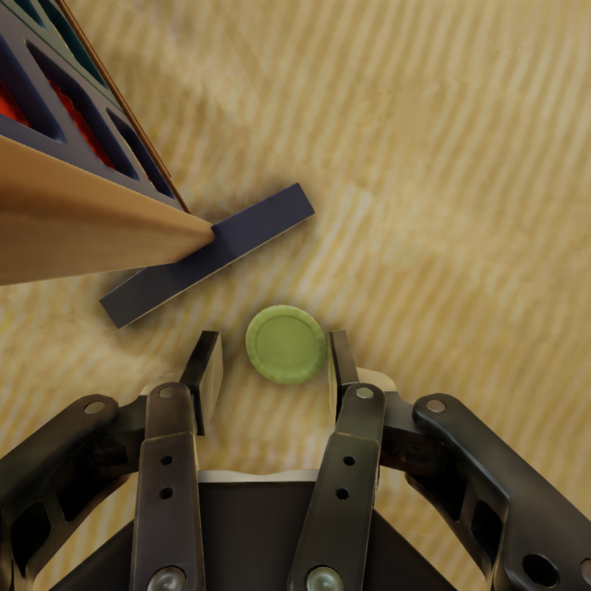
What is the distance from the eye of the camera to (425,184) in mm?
171

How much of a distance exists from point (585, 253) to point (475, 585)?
0.146 metres

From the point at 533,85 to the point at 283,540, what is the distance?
6.94 inches

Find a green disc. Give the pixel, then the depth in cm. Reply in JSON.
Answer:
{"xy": [297, 358], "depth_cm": 16.6}

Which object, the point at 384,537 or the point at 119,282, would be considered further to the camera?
the point at 119,282

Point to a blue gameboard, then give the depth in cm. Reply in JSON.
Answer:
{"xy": [58, 201], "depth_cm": 4.1}

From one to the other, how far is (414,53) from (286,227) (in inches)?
3.35

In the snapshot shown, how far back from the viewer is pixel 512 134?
0.523ft

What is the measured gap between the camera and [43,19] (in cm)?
8.7

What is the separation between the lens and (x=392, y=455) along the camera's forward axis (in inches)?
4.56

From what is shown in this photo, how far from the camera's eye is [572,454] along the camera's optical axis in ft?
0.554

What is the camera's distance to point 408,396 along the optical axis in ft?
0.564

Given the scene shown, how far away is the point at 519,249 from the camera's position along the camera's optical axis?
0.536ft

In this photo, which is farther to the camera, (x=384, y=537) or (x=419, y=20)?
(x=419, y=20)

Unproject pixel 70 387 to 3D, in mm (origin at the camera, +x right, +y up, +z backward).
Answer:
(-93, -38, -168)

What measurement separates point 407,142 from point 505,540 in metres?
0.146

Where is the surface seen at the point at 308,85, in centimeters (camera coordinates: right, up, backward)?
(0.5, 8.7, -16.9)

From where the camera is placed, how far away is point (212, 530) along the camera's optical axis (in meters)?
0.080
